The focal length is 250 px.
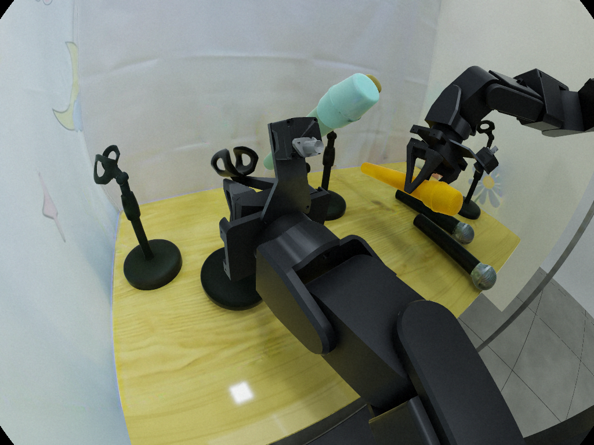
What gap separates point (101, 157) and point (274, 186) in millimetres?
249

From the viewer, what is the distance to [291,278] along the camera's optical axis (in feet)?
0.49

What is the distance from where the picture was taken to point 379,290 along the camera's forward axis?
0.15 metres

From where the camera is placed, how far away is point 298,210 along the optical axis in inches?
7.81

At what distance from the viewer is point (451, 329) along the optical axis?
0.359 feet

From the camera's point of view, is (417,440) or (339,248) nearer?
(417,440)

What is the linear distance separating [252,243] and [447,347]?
0.504 feet

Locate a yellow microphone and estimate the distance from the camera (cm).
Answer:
(445, 196), 29.5 cm

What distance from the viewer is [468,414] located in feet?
0.23

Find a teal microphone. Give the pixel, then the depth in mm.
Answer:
(354, 91), 199 mm

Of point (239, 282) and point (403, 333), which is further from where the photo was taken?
point (239, 282)

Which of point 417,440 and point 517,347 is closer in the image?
point 417,440

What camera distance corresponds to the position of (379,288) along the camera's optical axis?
14.7 cm

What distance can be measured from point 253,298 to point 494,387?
0.30 meters

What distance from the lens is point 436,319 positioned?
0.379 ft

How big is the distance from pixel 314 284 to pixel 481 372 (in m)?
0.11

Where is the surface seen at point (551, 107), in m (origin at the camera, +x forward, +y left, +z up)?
(0.241, -0.460, 0.208)

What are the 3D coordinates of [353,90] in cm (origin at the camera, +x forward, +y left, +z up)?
(19.9, -5.1, 11.9)

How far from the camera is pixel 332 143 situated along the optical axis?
0.47 meters

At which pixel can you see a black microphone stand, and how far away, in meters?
[466, 208], 0.582 meters
